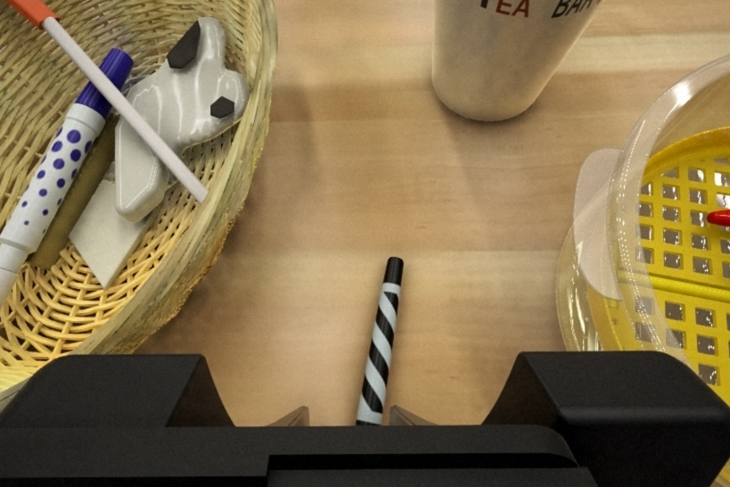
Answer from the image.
(1) Which direction and how far sideways to align the fingertips with the point at (159, 317)? Answer in a sentence.
Solution: The off-center distance of the point at (159, 317) from the gripper centerline is 68 millimetres to the left.
(2) is the white stick at pixel (50, 22) more right than the gripper fingers
Solution: No
(3) L/R offset to the striped marker at pixel (371, 385) from the tips? Answer in a sentence.
Solution: I need to move sideways to line up with the striped marker at pixel (371, 385), and the move is 9 millimetres to the right.
(4) What's the approach-axis offset to the white stick at pixel (50, 22) from the fingertips? Answer in a sentence.
Solution: Moving straight along its axis, the tool tip reaches the level of the white stick at pixel (50, 22) after 113 millimetres.
(5) What is the forward (approach-axis) distance from the jaw tips to the striped marker at pixel (371, 385)? Answer in a sentence.
Solution: Measured along the approach axis, the fingertips are short of the striped marker at pixel (371, 385) by 15 millimetres.
(6) The gripper must shift which way to line up with the polka dot marker at pixel (55, 164), left or right? Answer in a sentence.
Solution: The lateral correction needed for the polka dot marker at pixel (55, 164) is to the left.
(7) Operator question: how far should I jog the arm left/right and up/down to center on the point at (84, 258)? Answer in a sentence.
Solution: Getting the TCP in line with the point at (84, 258) takes 125 millimetres to the left and 31 millimetres up.
